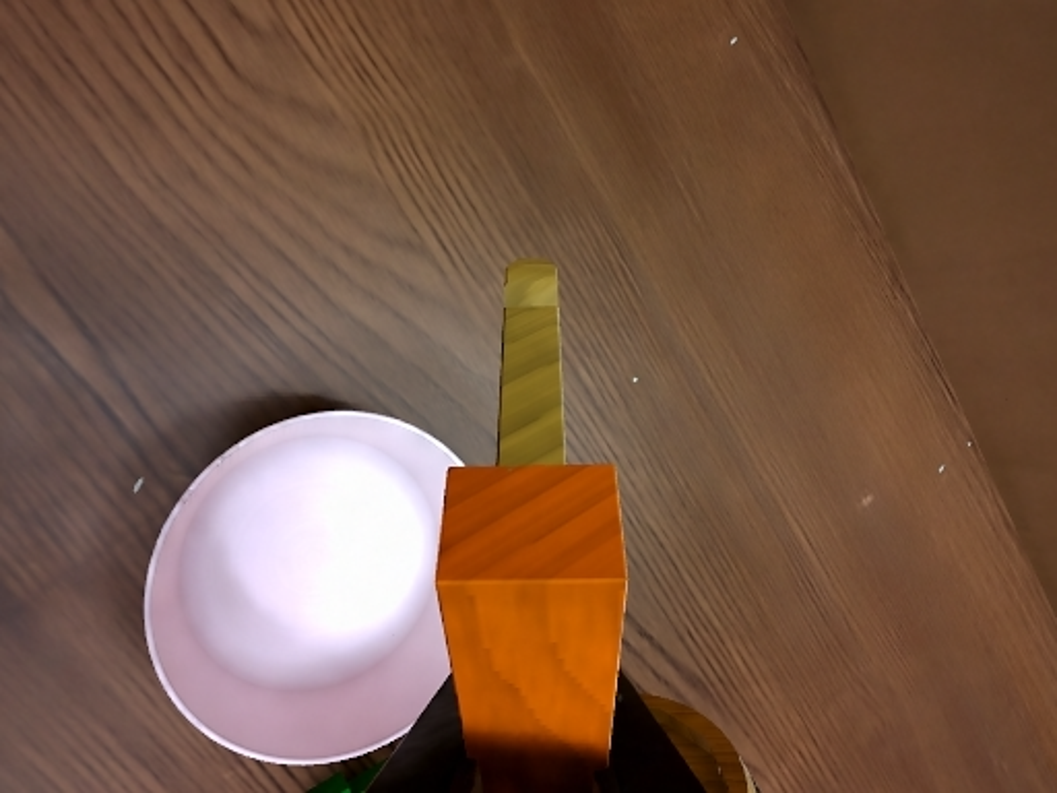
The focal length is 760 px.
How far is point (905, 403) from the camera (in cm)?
46.2
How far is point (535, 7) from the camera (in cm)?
34.1
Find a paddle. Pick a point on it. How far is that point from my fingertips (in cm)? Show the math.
Where the fingertips would meet: at (539, 703), depth: about 9.3 cm
Paddle: at (527, 643), depth: about 5.1 cm
Forward = object depth - fingertip depth = 5.1 - 9.3 = -4.2 cm
Right of the fingertips: about -0.1 cm
Down from the fingertips: about -2.1 cm
Distance = sqrt(forward^2 + right^2 + down^2) = sqrt((-4.2)^2 + (-0.1)^2 + (-2.1)^2) = 4.7 cm
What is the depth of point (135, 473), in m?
0.272
